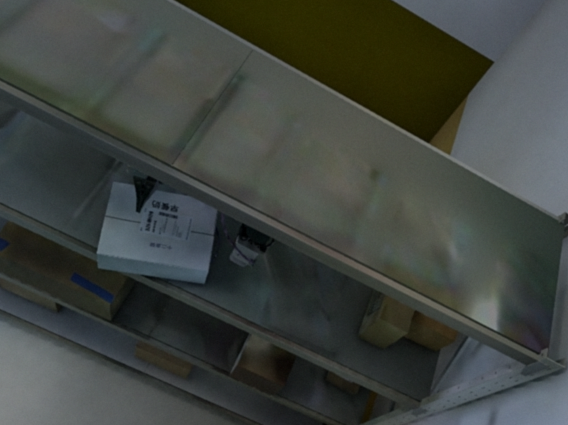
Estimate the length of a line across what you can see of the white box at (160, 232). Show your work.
True size ~ 22.9 cm
Opposite edges: (152, 276), (169, 192)
Size in the image = sqrt((169 - 152)**2 + (276 - 192)**2) = 86 px
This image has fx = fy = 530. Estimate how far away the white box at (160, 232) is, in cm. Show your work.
Depth = focal length * true size / size in the image = 530 * 22.9 / 86 = 141.1 cm
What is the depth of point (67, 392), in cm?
234.9
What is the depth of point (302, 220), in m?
1.034
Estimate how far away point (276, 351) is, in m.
1.862
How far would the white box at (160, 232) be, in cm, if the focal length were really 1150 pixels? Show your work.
Depth = focal length * true size / size in the image = 1150 * 22.9 / 86 = 306.2 cm
